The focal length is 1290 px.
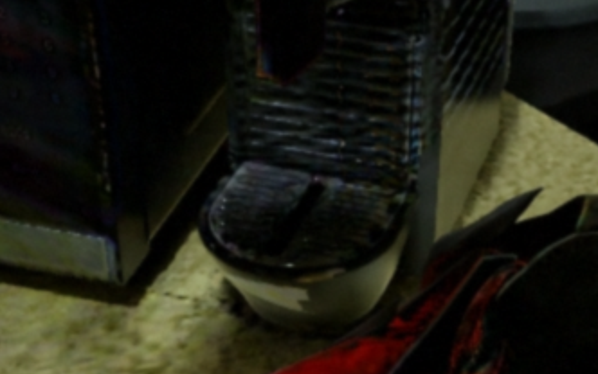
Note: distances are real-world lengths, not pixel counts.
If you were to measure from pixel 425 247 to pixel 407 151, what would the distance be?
0.06 m

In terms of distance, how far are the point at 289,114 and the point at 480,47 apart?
0.12 metres

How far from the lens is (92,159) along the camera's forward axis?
0.60 meters

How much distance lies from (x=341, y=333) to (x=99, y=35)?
0.612 ft

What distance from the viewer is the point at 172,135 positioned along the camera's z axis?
0.66 metres

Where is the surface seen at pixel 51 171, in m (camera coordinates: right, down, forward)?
(-0.115, -0.007, 0.609)

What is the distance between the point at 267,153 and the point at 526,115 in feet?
0.75

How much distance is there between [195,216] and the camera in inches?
28.48

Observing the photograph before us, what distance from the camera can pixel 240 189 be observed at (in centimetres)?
63.9

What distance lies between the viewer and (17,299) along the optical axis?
662 mm

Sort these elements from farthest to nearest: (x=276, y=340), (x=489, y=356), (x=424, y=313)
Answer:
(x=276, y=340) > (x=424, y=313) > (x=489, y=356)

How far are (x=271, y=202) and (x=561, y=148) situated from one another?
232mm

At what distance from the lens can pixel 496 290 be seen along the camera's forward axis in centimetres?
47.9

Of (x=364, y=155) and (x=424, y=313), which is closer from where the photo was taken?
(x=424, y=313)

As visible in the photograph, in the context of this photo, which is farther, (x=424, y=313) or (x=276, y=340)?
(x=276, y=340)

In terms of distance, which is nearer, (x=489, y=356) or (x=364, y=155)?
(x=489, y=356)

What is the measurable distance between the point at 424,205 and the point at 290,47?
353 millimetres

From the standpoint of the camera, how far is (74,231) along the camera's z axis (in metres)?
0.62

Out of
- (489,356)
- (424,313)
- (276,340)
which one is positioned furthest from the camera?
(276,340)

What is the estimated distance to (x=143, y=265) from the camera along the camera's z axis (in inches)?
26.97

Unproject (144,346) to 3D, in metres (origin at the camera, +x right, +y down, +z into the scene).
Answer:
(-0.074, 0.077, 0.628)

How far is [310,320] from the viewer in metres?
0.63

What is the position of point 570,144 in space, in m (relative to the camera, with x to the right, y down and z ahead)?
(0.165, -0.026, 0.784)
